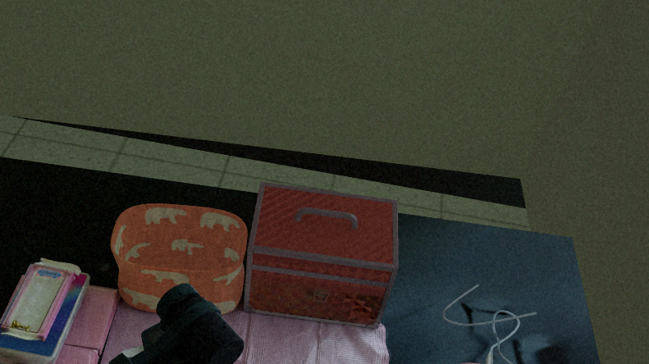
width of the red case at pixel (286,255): 9 inches.
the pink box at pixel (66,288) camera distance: 41 inches.
